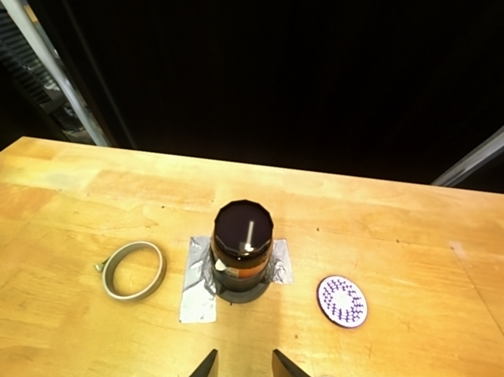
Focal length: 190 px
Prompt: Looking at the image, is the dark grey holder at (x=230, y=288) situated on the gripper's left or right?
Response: left

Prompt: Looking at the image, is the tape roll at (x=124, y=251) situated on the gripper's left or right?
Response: left

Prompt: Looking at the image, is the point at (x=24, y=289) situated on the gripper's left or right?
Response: left

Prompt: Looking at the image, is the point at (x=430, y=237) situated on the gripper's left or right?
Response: right

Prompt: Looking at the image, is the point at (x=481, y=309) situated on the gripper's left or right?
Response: right

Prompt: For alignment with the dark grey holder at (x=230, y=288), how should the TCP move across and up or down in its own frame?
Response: left: 1.2 centimetres, then down: 8.0 centimetres

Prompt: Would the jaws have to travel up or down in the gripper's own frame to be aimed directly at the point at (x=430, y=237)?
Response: down

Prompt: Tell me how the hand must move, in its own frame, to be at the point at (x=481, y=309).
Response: right: 34.1 centimetres, then down: 11.4 centimetres, then forward: 13.8 centimetres

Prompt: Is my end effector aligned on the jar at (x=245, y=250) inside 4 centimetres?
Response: yes

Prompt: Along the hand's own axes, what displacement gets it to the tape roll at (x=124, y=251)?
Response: left: 17.9 centimetres, then down: 5.0 centimetres, then forward: 18.6 centimetres

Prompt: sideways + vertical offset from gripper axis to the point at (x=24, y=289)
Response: left: 31.1 centimetres, then down: 9.3 centimetres

